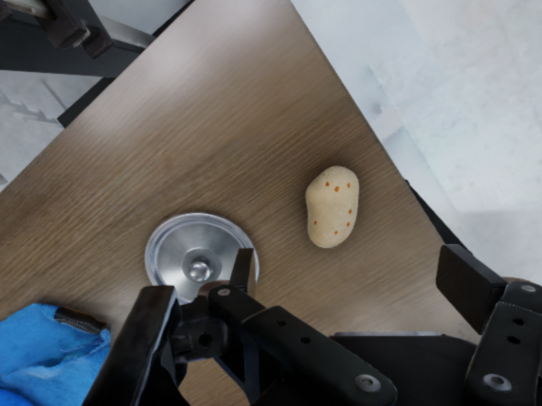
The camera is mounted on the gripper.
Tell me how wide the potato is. ~1.4 inches
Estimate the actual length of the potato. ~2.3 inches
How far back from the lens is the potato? ~9.2 inches
